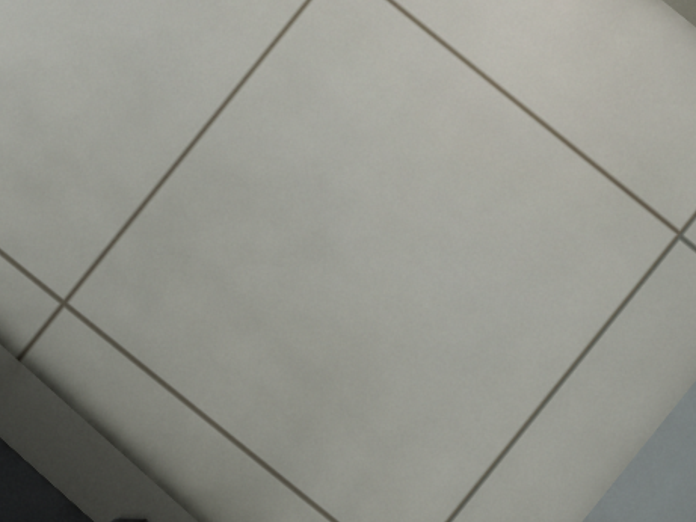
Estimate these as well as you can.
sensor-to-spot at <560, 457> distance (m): 1.29
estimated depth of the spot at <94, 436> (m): 1.25
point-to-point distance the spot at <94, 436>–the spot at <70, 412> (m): 0.03
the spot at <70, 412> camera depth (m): 1.26
